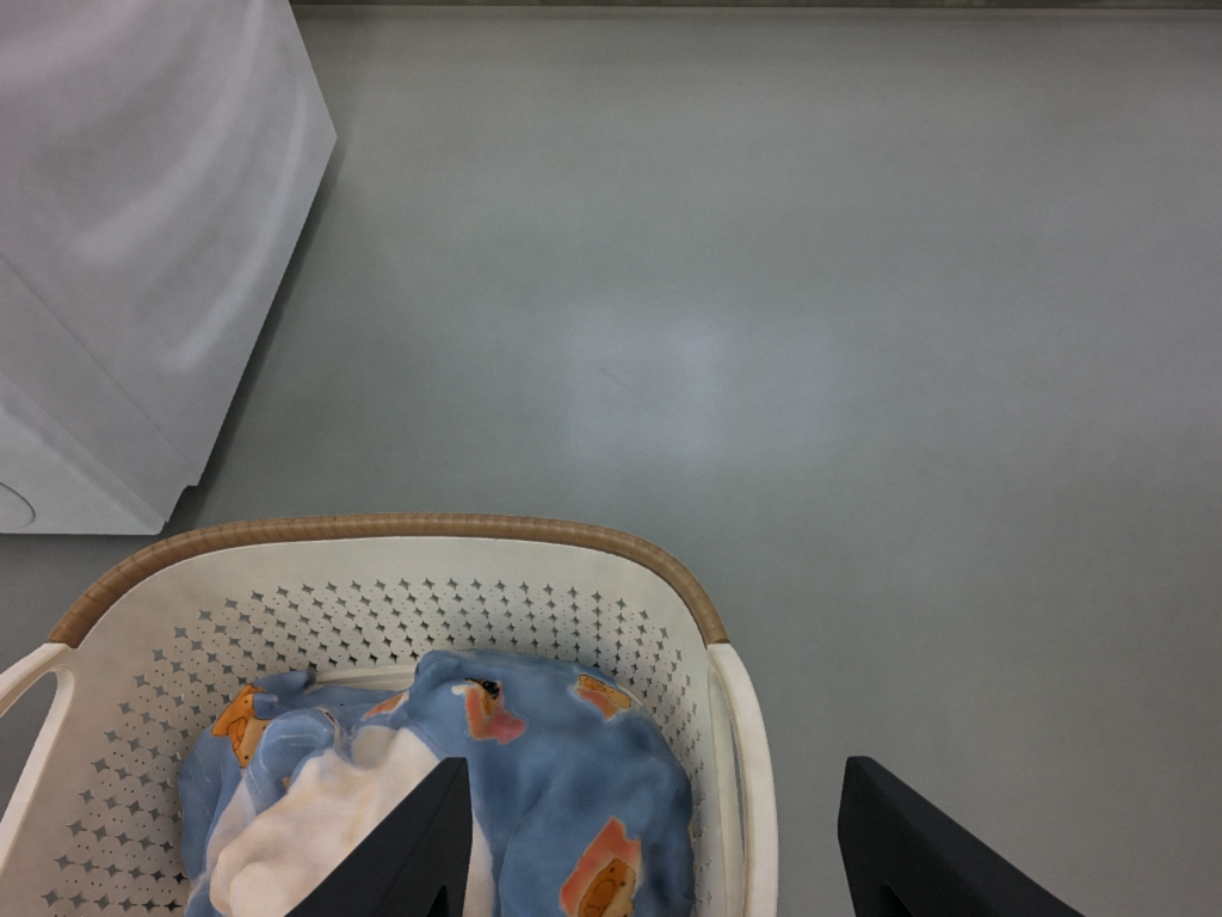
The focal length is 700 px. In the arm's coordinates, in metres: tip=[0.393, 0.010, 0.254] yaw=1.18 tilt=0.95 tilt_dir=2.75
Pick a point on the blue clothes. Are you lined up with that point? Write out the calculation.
Blue clothes: pixel (569, 763)
Going straight down, the gripper lands at: (629, 890)
Offset right in the image ≈ -0.026 m
Offset up in the image ≈ 0.047 m
Image right, in the arm's axes = (cos(yaw), sin(yaw)) = (cos(1.18), sin(1.18)) = (0.381, 0.925)
Image up, in the arm's axes = (-sin(yaw), cos(yaw)) = (-0.925, 0.381)
Move = offset right × image right + offset up × image up = -0.026 × (0.381, 0.925) + 0.047 × (-0.925, 0.381) = (-0.053, -0.006) m
Target = tip + move = (0.393, 0.010) + (-0.053, -0.006) = (0.340, 0.004) m
Length of the move = √((-0.053)² + (-0.006)²) = 0.053 m
Lined up (within 0.02 m)? 0.053 ≥ 0.02, so no
